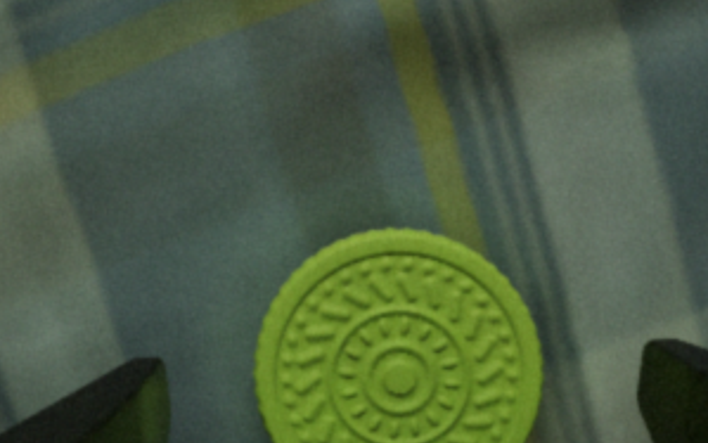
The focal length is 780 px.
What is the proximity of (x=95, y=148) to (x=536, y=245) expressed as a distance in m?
0.07

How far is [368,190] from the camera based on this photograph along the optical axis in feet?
0.40

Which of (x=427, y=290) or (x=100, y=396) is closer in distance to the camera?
(x=100, y=396)

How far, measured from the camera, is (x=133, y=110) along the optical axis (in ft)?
0.40

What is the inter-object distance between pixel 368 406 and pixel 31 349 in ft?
0.18

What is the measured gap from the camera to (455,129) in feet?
0.40

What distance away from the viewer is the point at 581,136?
0.407ft

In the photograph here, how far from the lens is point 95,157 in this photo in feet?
0.40

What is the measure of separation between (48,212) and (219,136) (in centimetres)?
2.9

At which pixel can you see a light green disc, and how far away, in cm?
[420,420], 11.7 cm

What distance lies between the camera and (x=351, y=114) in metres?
0.12

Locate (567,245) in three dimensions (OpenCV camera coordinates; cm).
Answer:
(3.4, 0.4, 12.4)

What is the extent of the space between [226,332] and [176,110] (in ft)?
0.12

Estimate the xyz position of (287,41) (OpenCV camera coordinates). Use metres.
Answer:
(-0.010, -0.027, 0.122)

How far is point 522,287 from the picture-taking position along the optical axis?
12.4cm

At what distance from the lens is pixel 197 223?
122mm

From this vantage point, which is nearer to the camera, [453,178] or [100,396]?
[100,396]
